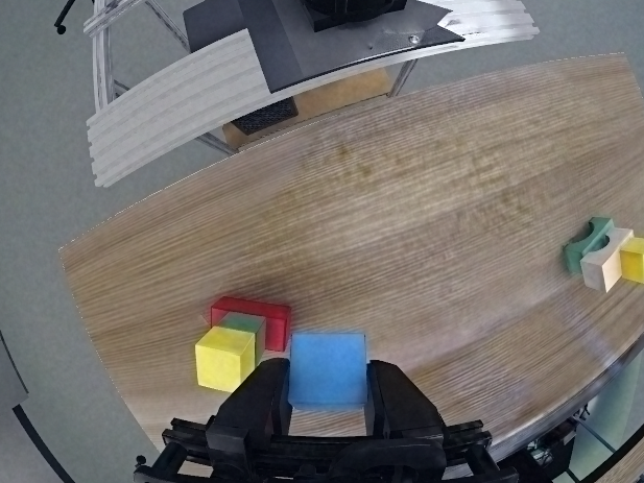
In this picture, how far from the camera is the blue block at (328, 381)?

~10.2 cm

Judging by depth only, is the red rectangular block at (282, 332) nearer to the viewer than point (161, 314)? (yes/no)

yes

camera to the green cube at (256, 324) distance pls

~19.2 cm

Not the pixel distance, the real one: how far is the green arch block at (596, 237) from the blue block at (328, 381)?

~28.1 cm

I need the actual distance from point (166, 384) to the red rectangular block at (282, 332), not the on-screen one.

~16.6 cm

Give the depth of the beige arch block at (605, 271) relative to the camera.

~16.8 cm

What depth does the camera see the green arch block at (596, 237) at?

~19.3 cm

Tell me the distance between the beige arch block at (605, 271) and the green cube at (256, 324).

~29.2 cm

